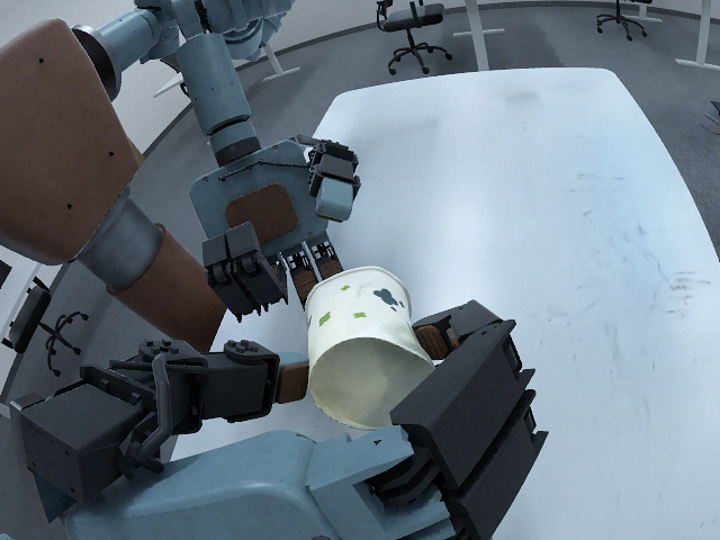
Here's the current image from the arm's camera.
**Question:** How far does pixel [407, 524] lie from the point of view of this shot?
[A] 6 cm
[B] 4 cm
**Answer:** A

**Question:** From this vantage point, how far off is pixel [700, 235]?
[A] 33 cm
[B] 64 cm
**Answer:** A

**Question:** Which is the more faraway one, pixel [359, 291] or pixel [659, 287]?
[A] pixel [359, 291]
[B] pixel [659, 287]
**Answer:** B

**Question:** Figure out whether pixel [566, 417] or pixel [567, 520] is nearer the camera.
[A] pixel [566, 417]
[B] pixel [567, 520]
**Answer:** B

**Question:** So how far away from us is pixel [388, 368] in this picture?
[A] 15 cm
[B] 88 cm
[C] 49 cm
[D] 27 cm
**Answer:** A

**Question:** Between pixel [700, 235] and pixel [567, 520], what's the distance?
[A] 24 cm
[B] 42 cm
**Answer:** B

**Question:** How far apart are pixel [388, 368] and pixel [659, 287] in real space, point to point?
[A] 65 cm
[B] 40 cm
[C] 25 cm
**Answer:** B

